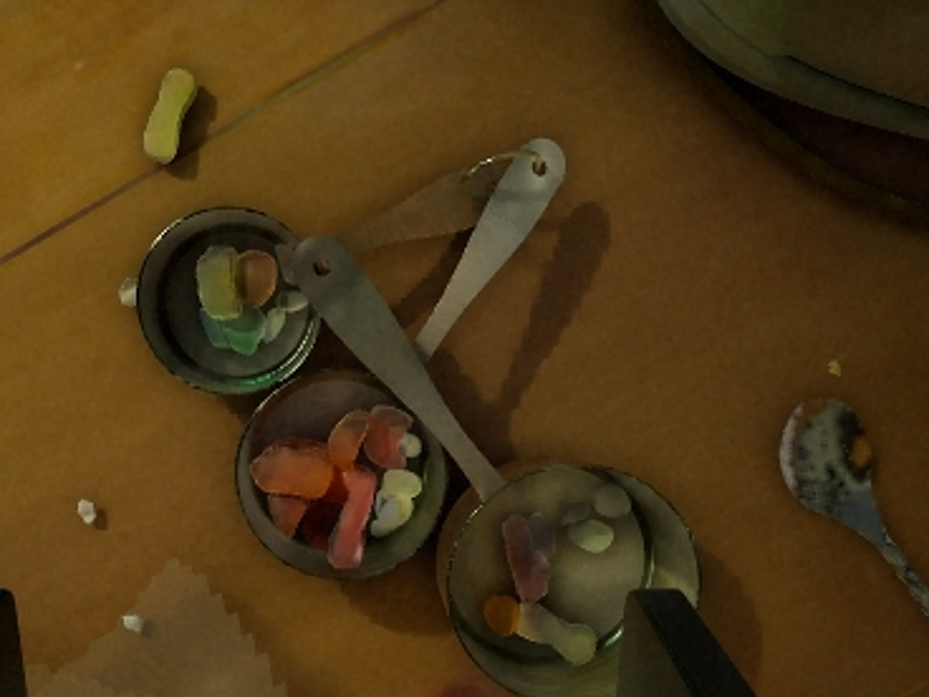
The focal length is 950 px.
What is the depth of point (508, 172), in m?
0.31
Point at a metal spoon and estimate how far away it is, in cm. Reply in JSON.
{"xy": [839, 478], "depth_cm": 35.3}
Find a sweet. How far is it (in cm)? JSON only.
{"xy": [218, 289], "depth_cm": 32.1}
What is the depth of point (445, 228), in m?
0.32
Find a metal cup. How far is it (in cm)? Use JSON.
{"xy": [465, 546], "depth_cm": 35.3}
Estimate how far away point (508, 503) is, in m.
0.35
